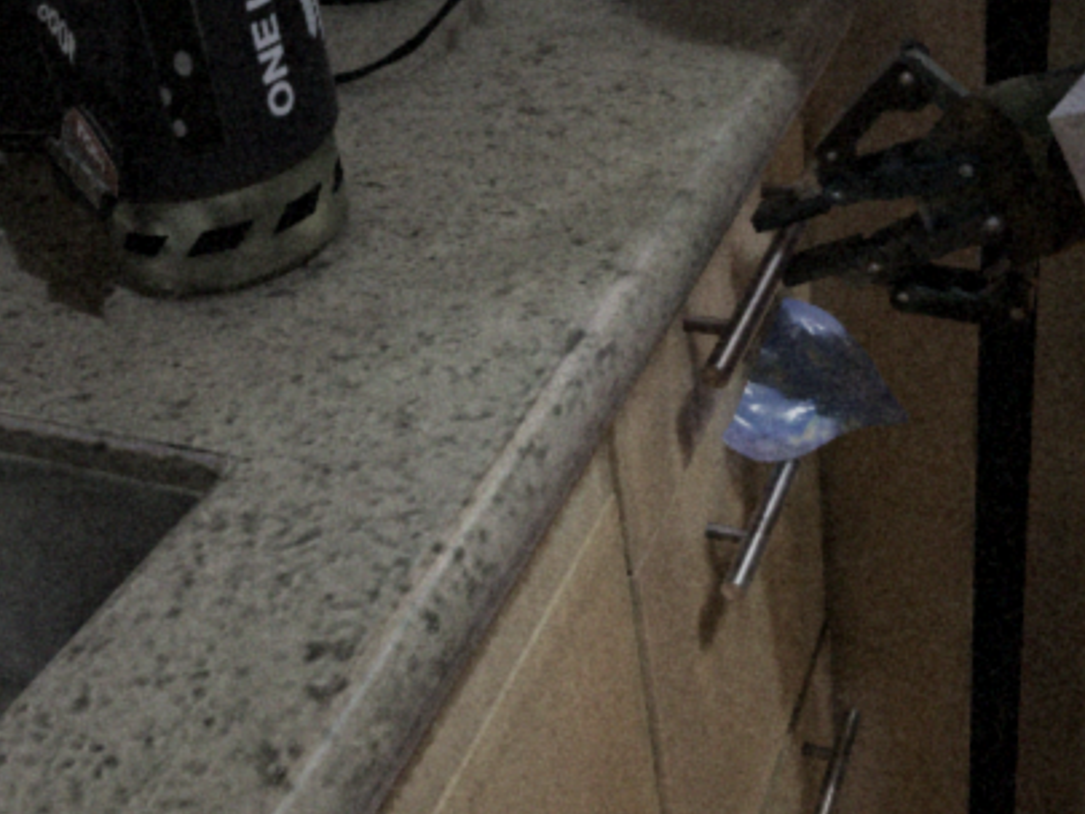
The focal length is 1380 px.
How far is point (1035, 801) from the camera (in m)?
1.040
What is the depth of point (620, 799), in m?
0.601
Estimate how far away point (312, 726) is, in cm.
33.1
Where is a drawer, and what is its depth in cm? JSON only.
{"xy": [713, 585], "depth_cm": 69.7}
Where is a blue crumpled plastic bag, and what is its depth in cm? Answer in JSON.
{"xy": [829, 384], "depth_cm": 73.7}
